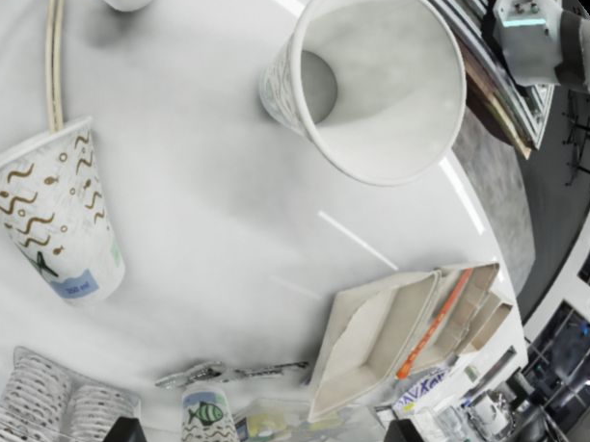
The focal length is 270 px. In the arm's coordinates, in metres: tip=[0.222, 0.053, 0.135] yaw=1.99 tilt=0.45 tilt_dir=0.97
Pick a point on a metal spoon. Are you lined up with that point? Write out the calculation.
Metal spoon: pixel (173, 380)
Going straight down, the gripper lands at: (219, 234)
Gap right in the image ≈ -0.080 m
Gap up in the image ≈ -0.191 m
Image right, in the arm's axes = (cos(yaw), sin(yaw)) = (cos(1.99), sin(1.99)) = (-0.407, 0.913)
Image up, in the arm's axes = (-sin(yaw), cos(yaw)) = (-0.913, -0.407)
Move = gap right × image right + gap up × image up = -0.080 × (-0.407, 0.913) + (-0.191) × (-0.913, -0.407) = (0.207, 0.005) m
New position = tip + move = (0.222, 0.053) + (0.207, 0.005) = (0.429, 0.058) m
Distance to move = √(0.207² + 0.005²) = 0.207 m
Lined up (within 0.02 m)? 0.207 ≥ 0.02, so no
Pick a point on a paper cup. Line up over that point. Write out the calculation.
Paper cup: pixel (40, 183)
Going straight down, the gripper lands at: (219, 234)
Gap right in the image ≈ -0.095 m
Gap up in the image ≈ 0.079 m
Image right, in the arm's axes = (cos(yaw), sin(yaw)) = (cos(1.99), sin(1.99)) = (-0.407, 0.913)
Image up, in the arm's axes = (-sin(yaw), cos(yaw)) = (-0.913, -0.407)
Move = gap right × image right + gap up × image up = -0.095 × (-0.407, 0.913) + 0.079 × (-0.913, -0.407) = (-0.033, -0.119) m
New position = tip + move = (0.222, 0.053) + (-0.033, -0.119) = (0.189, -0.066) m
Distance to move = √((-0.033)² + (-0.119)²) = 0.123 m
Lined up before moving (within 0.02 m)? 0.123 ≥ 0.02, so no
